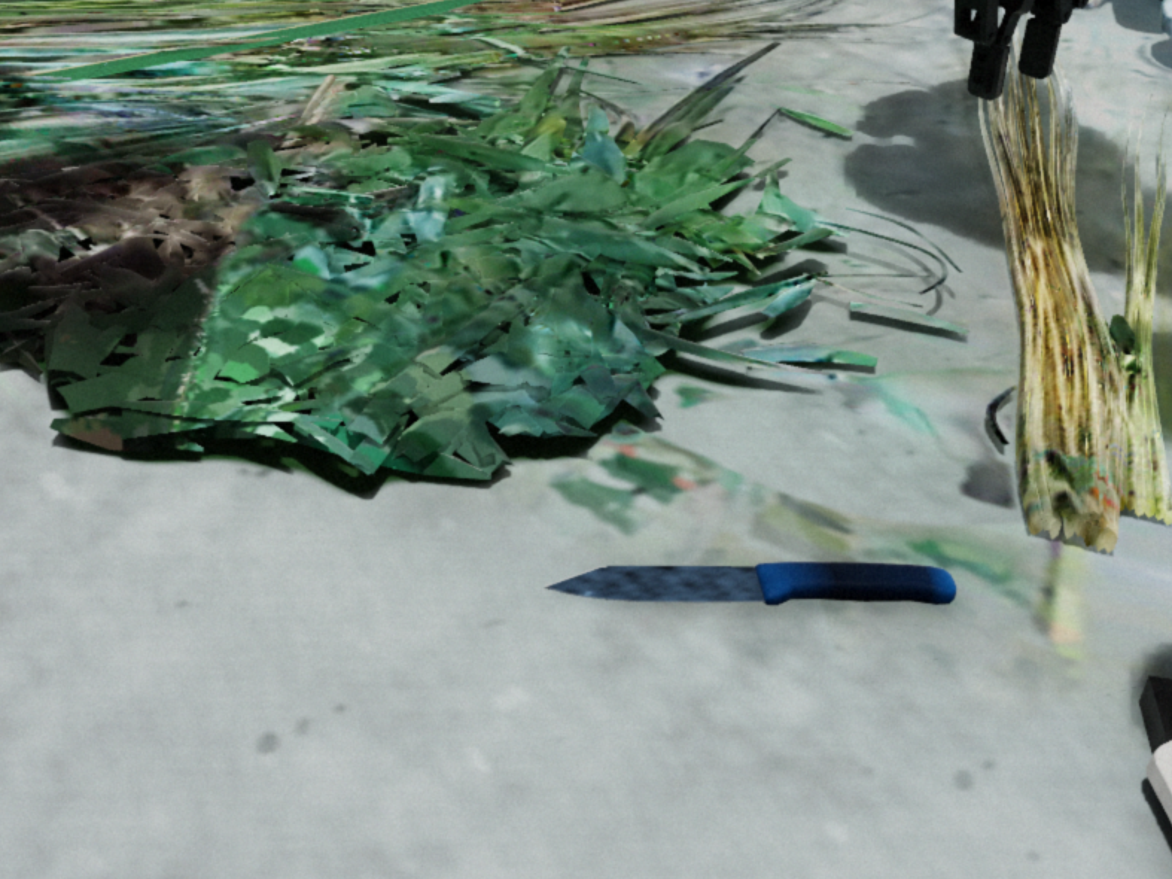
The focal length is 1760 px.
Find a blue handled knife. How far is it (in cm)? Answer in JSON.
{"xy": [667, 583], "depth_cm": 88.6}
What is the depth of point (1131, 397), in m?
1.032
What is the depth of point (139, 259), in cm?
109.5
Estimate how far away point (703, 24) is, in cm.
150.3
